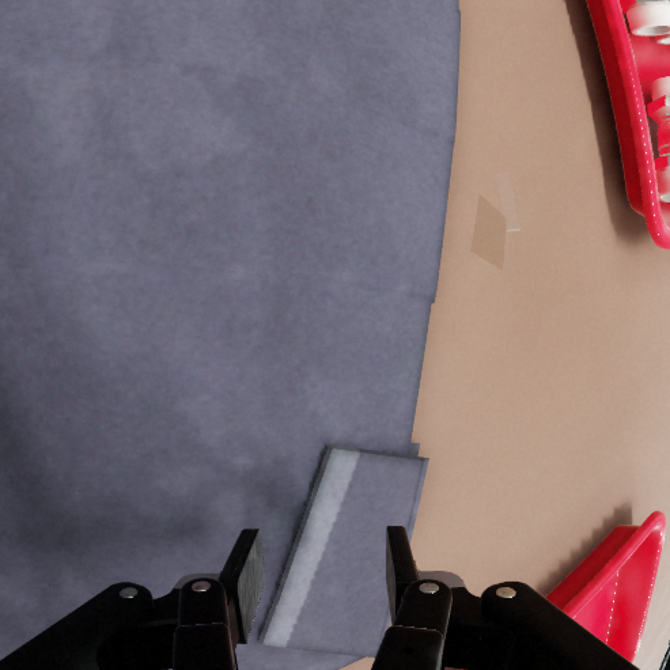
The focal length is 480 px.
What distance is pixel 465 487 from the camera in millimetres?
247

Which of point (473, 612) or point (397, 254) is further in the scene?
point (397, 254)

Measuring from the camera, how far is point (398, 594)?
111 millimetres

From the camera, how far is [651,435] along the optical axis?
0.372 meters

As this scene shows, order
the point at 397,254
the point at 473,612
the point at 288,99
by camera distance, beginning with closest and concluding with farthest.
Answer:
the point at 473,612 < the point at 288,99 < the point at 397,254

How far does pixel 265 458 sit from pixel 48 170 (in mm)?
131

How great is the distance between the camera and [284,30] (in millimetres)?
164

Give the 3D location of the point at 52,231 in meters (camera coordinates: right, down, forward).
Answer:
(-0.090, -0.036, 0.136)

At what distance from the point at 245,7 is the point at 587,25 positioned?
0.256 meters

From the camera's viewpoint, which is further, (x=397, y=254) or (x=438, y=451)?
(x=438, y=451)

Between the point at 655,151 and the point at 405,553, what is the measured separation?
375mm

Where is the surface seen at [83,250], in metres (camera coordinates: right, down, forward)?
(-0.081, -0.029, 0.142)

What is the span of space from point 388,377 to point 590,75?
0.846 ft

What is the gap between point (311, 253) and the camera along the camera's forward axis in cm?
18.2

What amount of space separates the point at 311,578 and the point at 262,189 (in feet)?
0.529

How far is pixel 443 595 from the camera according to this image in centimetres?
10.0

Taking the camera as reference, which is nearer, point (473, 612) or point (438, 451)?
point (473, 612)

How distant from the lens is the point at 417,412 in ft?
0.733

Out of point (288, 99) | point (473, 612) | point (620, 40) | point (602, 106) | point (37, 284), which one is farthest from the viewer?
point (602, 106)

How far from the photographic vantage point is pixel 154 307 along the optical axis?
156 mm

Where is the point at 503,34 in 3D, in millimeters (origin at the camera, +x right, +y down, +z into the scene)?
(89, -172, 226)

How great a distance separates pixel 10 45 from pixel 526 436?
31.4 cm

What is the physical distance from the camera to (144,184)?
14.9 centimetres
